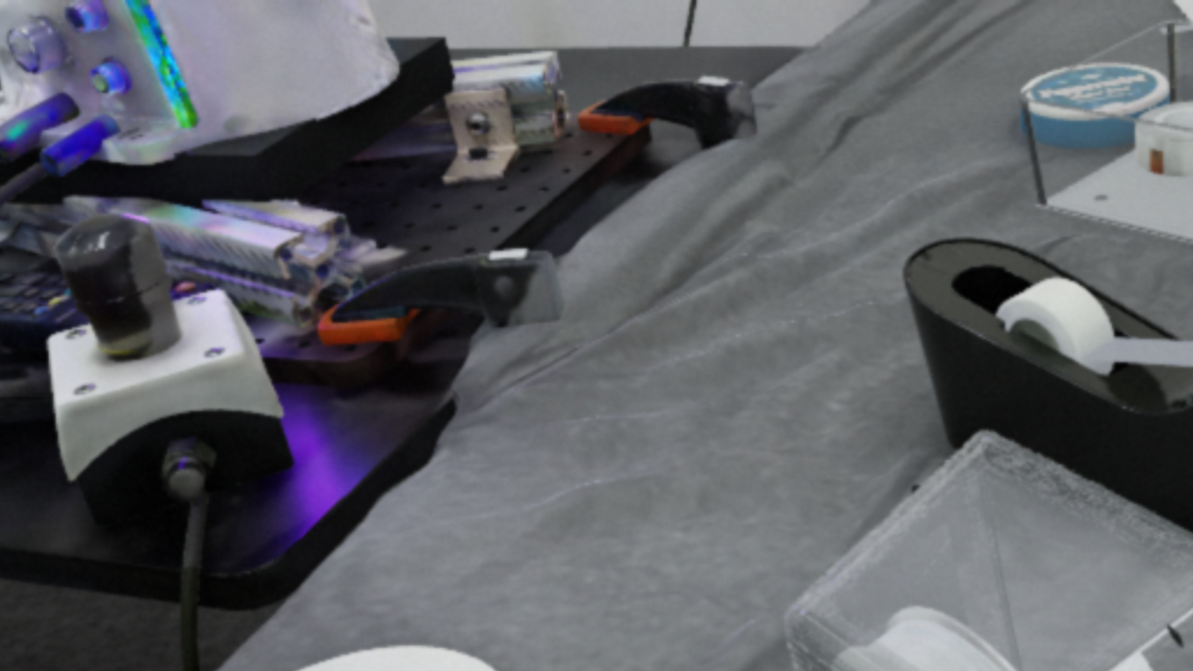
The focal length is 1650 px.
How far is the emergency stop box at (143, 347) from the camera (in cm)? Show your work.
Actual span ≈ 11.3 cm
Opposite edges: (101, 214), (193, 499)
Span in the image = √((193 - 101)² + (499 - 214)²) = 299 px
Depth = focal length × actual span / span in the image = 1650 × 11.3 / 299 = 62.4 cm
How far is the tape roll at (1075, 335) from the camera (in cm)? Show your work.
Actual span ≈ 3.6 cm
Opposite edges: (1016, 295), (1111, 339)
Span in the image = √((1111 - 1016)² + (339 - 295)²) = 105 px
Depth = focal length × actual span / span in the image = 1650 × 3.6 / 105 = 56.6 cm
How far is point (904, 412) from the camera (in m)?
0.648
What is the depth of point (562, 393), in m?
0.681
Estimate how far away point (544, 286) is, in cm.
71.2
